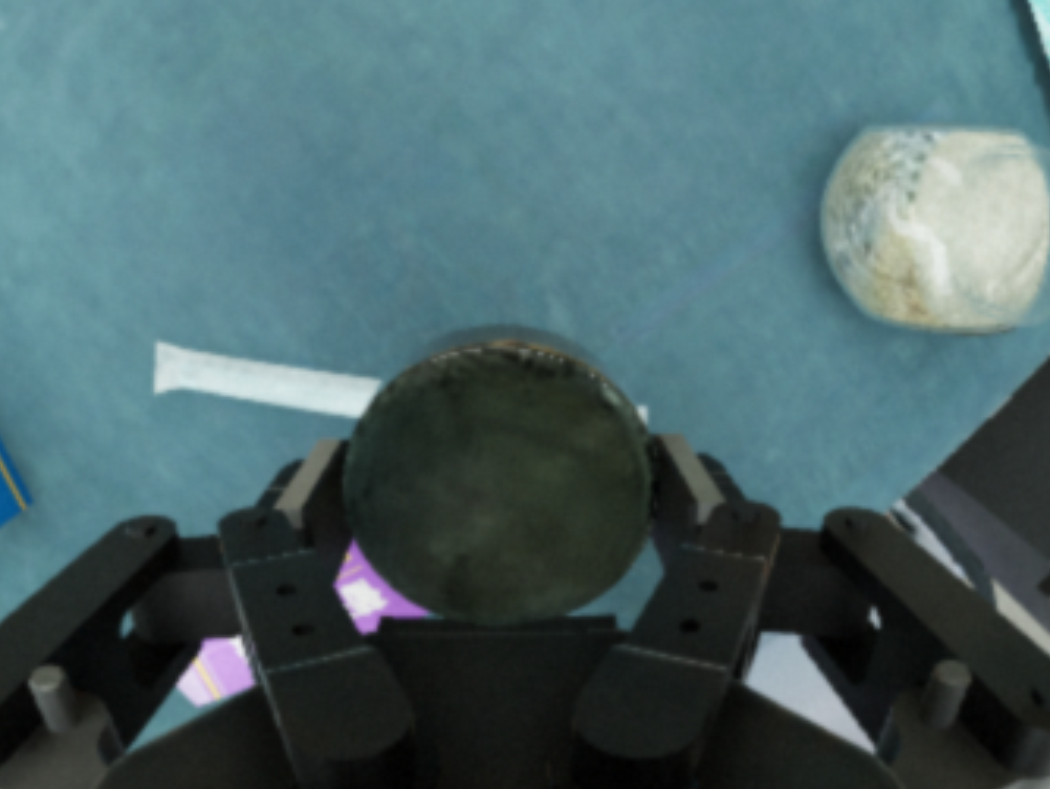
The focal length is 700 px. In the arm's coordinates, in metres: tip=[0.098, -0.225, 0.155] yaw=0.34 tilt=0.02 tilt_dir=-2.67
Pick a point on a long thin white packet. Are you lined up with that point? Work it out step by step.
Long thin white packet: pixel (350, 391)
Where the gripper would land: (508, 330)
Gap right in the image ≈ -0.068 m
Gap up in the image ≈ -0.024 m
Image right, in the arm's axes = (cos(yaw), sin(yaw)) = (cos(0.34), sin(0.34)) = (0.943, 0.333)
Image up, in the arm's axes = (-sin(yaw), cos(yaw)) = (-0.333, 0.943)
Move = gap right × image right + gap up × image up = -0.068 × (0.943, 0.333) + (-0.024) × (-0.333, 0.943) = (-0.056, -0.045) m
New position = tip + move = (0.098, -0.225) + (-0.056, -0.045) = (0.042, -0.270) m
Length of the move = √((-0.056)² + (-0.045)²) = 0.072 m
Lined up (within 0.02 m)? 0.072 ≥ 0.02, so no
